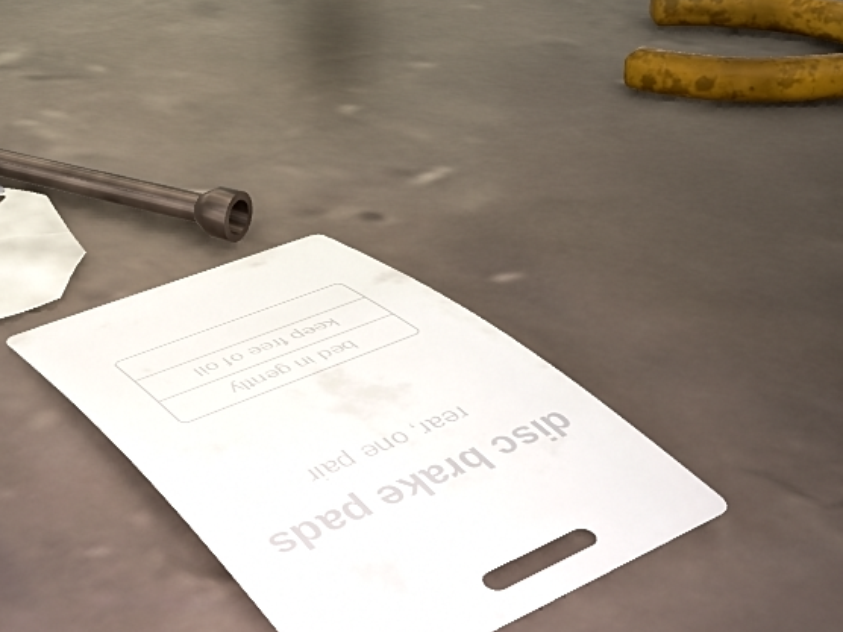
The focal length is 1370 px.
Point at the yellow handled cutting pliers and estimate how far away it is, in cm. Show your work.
Position in the image: (789, 76)
Edge pixels: (737, 101), (738, 56)
Apparent size = √((738 - 737)² + (101 - 56)²) = 45 px
True size ≈ 1.4 cm
Depth = focal length · true size / apparent size = 1370 · 1.4 / 45 = 42.6 cm
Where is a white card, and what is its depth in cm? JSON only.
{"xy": [445, 437], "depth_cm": 29.1}
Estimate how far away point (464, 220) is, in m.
0.387
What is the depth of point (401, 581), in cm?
25.8
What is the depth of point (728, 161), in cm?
41.0
